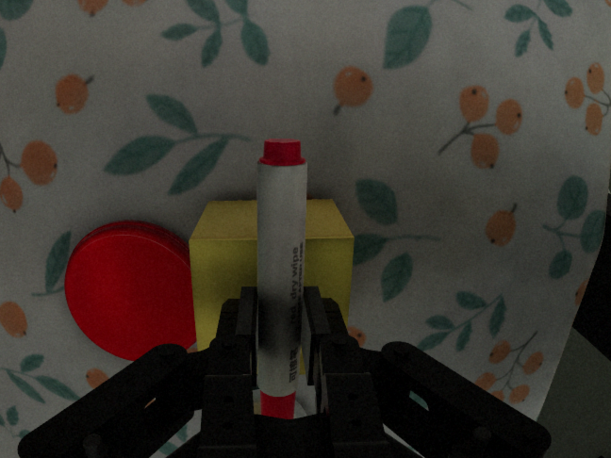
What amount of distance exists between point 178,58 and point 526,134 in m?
0.216

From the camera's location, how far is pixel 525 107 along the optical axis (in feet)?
0.787

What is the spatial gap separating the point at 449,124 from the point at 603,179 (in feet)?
0.444

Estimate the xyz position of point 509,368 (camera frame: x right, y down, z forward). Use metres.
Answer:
(0.163, 0.111, 0.301)

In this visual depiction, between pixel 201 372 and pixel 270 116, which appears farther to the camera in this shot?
pixel 270 116

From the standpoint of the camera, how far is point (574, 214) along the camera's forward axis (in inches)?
10.33

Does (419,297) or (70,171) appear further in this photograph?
(419,297)

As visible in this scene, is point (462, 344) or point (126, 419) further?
point (462, 344)

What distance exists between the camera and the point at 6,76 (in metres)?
0.203

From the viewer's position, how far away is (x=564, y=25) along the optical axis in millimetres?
225

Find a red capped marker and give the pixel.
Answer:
[277, 361]

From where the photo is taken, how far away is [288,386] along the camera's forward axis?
0.167 metres

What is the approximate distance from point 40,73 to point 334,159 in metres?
0.183

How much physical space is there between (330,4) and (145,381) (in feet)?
0.672

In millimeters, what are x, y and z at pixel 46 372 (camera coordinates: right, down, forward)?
(-193, 112, 269)

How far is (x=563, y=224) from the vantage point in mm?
264

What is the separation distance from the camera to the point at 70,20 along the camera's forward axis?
198 mm

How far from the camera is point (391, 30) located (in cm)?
22.0
